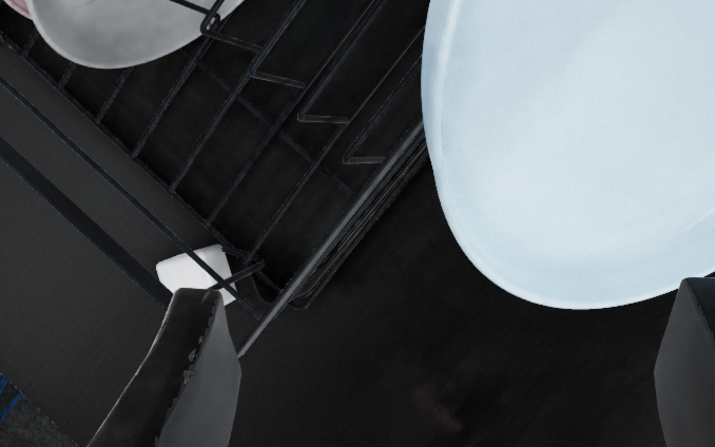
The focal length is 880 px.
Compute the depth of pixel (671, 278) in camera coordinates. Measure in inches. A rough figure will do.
Approximately 11 in
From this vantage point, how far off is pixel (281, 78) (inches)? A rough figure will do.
Approximately 16 in
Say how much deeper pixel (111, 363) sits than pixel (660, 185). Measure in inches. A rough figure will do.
Approximately 11 in
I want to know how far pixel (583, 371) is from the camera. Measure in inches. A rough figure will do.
Approximately 18 in
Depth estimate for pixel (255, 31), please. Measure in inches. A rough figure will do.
Approximately 19 in
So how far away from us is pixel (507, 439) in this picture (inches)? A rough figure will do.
Approximately 19 in
